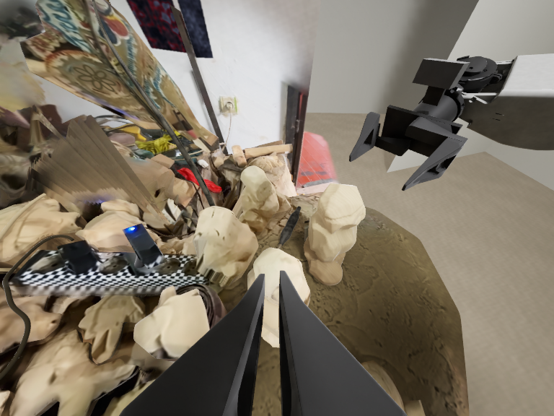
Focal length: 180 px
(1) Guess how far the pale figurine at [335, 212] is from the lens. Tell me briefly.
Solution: I'd estimate 25.3 cm.
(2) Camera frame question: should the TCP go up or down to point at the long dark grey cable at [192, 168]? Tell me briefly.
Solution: Up from the camera's view.
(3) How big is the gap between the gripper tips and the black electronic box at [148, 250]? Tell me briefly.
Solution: Around 27.0 cm to the black electronic box at [148, 250].
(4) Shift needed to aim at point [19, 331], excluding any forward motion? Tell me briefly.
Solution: Approximately 34.3 cm left and 16.5 cm down.
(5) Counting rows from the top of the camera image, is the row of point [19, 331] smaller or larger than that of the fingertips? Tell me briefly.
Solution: The row number is larger for point [19, 331].
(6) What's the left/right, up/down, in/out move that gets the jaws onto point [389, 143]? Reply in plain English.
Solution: 19.4 cm right, 6.5 cm up and 25.6 cm forward in the gripper frame.
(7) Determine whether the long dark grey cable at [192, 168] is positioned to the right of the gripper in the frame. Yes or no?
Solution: No.
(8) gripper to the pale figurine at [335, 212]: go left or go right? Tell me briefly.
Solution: Going by the photo, right.
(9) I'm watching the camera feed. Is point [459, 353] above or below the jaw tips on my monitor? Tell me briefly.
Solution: In the shot, point [459, 353] is below the jaw tips.
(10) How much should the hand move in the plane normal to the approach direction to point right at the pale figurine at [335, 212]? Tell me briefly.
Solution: It's 8.2 cm right and 2.1 cm down.
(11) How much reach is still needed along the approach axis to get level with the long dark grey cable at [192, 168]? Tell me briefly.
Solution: Roughly 19.0 cm ahead of the tips.
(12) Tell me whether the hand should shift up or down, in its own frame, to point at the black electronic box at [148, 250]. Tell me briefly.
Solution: Move the gripper down.
